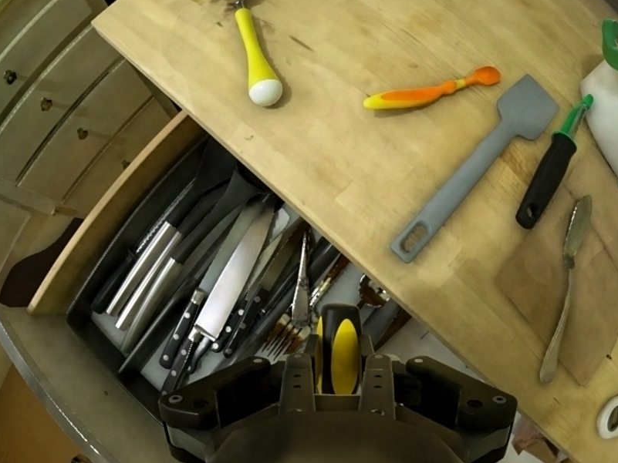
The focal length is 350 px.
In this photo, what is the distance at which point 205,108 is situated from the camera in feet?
0.934

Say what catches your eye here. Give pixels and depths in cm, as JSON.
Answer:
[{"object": "large knife", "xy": [215, 312], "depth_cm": 41.7}, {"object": "black handled green peeler", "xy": [553, 172], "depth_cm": 25.4}, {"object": "grey spatula", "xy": [538, 109], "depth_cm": 28.2}, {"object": "black serving spoon", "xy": [220, 158], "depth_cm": 45.3}, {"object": "metal cutlery", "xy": [300, 307], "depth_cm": 42.0}, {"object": "kitchen utensil", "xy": [235, 191], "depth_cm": 41.6}]

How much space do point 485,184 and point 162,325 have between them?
40.5 cm

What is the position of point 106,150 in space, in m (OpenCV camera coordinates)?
(-0.635, -0.259, 0.939)

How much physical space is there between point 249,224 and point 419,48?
292 mm

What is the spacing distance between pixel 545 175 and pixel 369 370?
250 millimetres

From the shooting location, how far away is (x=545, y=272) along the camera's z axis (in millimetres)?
257

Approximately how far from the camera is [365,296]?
43.0 centimetres

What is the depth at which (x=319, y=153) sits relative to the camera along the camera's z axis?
0.277 meters

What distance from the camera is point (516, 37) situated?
30.5 centimetres

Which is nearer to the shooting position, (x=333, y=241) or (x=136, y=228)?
(x=333, y=241)

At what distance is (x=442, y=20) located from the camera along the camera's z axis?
30.5 centimetres

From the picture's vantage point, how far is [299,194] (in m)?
0.271

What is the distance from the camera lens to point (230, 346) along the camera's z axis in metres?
0.406

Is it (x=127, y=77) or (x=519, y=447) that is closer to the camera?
(x=519, y=447)

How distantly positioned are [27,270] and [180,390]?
124.0cm

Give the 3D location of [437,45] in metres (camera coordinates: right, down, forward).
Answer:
(0.125, -0.191, 0.298)

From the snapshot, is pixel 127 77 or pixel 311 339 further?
pixel 127 77
